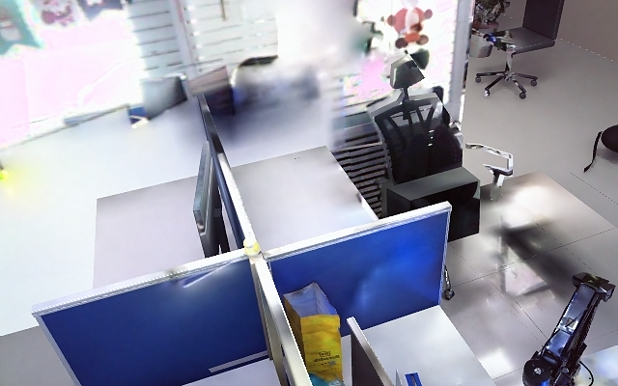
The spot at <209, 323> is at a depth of 156 cm.
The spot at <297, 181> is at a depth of 253 cm.
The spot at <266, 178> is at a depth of 258 cm.
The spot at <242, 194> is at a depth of 247 cm.
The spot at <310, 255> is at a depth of 147 cm.
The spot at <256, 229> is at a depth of 225 cm.
